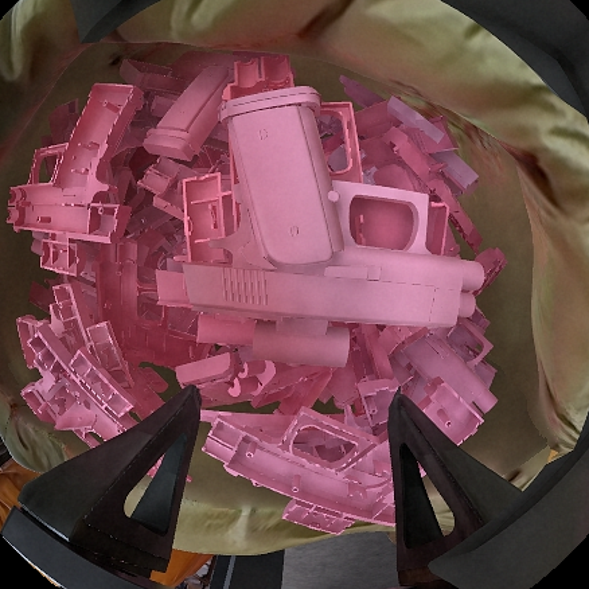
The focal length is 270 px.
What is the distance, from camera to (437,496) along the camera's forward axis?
0.447 feet

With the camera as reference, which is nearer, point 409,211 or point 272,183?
point 272,183

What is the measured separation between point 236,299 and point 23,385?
9.97 inches

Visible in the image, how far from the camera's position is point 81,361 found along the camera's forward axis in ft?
0.409

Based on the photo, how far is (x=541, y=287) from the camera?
0.088m

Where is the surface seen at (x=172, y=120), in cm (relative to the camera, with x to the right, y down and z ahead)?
(-7.9, -11.1, 13.5)

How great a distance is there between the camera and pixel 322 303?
0.376 ft

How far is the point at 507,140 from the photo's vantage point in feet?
0.220

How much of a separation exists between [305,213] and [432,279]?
0.211 feet

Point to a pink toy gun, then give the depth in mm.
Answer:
(293, 269), 114 mm

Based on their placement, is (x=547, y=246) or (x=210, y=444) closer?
(x=547, y=246)

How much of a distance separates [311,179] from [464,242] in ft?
0.842

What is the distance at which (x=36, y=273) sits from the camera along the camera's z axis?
9.08 inches

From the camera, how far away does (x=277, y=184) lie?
0.330 feet

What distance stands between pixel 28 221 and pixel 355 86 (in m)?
0.294

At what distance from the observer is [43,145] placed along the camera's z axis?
6.07 inches

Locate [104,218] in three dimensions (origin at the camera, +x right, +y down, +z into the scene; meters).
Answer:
(-0.121, -0.046, 0.136)

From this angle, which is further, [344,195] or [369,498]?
[369,498]
